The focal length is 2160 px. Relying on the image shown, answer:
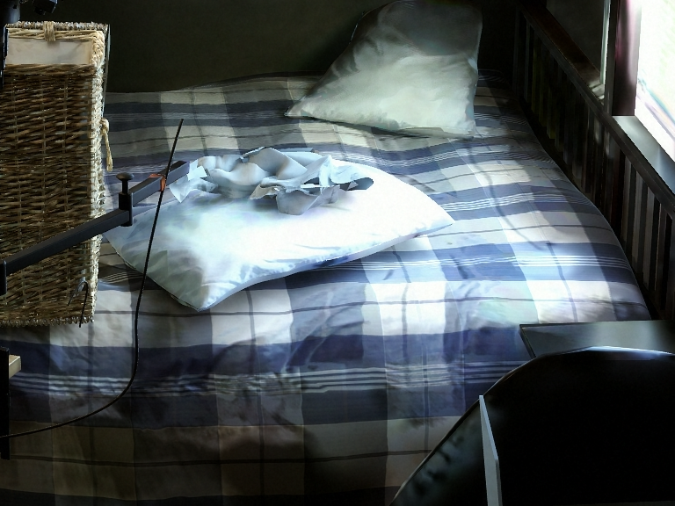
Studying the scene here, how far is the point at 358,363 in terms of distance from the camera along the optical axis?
4.197 metres

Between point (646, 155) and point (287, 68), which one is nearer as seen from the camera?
point (646, 155)

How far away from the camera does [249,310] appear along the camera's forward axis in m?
4.212

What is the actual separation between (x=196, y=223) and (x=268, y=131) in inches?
33.30

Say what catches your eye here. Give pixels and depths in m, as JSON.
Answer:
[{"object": "light grey cloth", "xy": [286, 180], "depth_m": 4.313}, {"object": "pillow", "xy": [429, 87], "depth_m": 5.191}]

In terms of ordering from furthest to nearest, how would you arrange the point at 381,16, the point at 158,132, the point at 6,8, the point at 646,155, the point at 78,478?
the point at 381,16, the point at 158,132, the point at 646,155, the point at 78,478, the point at 6,8

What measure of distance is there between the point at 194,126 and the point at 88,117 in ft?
3.812

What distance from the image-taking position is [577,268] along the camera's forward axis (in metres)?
4.430

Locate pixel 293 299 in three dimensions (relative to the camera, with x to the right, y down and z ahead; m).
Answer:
(-0.086, 0.093, 4.253)

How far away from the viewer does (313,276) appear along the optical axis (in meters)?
4.328

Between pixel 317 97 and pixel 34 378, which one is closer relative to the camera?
pixel 34 378

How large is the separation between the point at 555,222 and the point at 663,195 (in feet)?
1.075

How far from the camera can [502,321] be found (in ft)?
13.982

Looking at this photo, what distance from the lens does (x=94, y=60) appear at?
3.974m

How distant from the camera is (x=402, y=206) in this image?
441.4 cm

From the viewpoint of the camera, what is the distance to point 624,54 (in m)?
4.650

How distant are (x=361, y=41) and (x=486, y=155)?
1.904 ft

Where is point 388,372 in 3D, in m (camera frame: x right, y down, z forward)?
(0.100, 0.232, 4.206)
